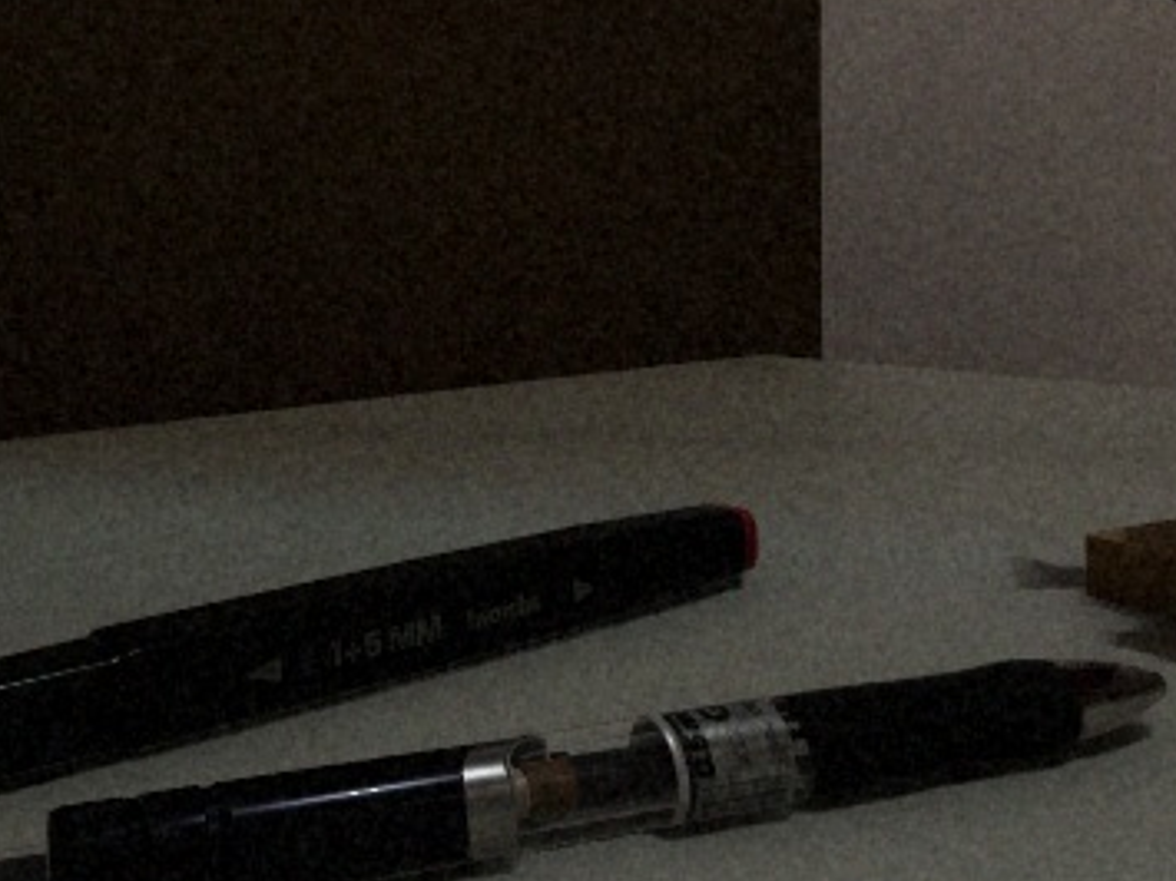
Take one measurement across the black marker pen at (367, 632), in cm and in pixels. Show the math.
Physical span ≈ 1.7 cm
Opposite edges: (352, 573), (380, 684)
Span in pixels = sqrt((380 - 352)^2 + (684 - 573)^2) = 114 px
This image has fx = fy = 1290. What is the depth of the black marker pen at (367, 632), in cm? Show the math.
Depth = focal length * physical span / span in pixels = 1290 * 1.7 / 114 = 19.2 cm
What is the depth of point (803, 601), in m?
0.232
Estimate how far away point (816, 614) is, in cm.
22.4
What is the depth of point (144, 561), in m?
0.277
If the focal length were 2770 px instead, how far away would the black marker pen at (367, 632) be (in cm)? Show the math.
Depth = focal length * physical span / span in pixels = 2770 * 1.7 / 114 = 41.3 cm
